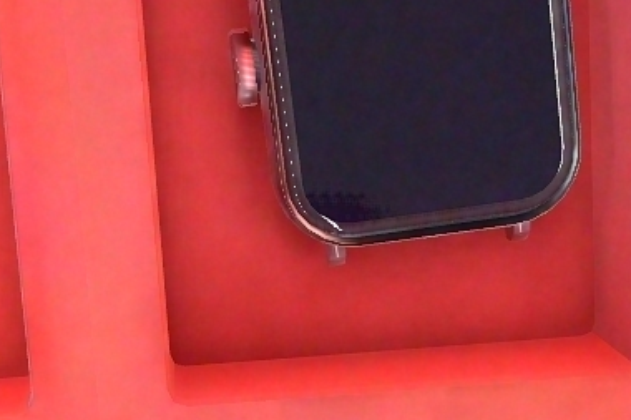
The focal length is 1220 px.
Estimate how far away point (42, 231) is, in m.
0.140
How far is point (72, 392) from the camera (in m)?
0.143
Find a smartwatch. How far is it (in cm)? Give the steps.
Pixel: (432, 2)
Edge pixels: (230, 63), (571, 17)
Apparent span = √((571 - 230)² + (63 - 17)²) = 344 px
Actual span ≈ 3.8 cm
Depth = focal length × actual span / apparent span = 1220 × 3.8 / 344 = 13.5 cm
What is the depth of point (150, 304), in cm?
14.1
